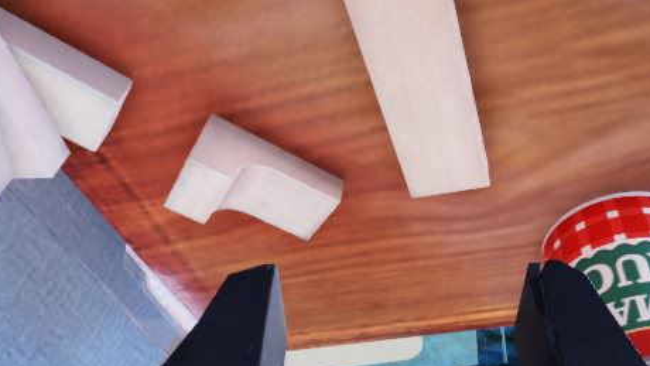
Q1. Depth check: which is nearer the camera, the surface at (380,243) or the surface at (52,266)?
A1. the surface at (380,243)

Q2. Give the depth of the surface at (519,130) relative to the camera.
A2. 8.2 in

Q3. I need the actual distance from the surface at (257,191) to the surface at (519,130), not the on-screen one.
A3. 4.1 in

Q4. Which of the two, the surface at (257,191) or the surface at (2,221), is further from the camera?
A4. the surface at (2,221)

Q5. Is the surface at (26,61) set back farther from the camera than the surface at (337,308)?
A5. no

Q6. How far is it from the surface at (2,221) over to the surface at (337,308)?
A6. 9.6 in

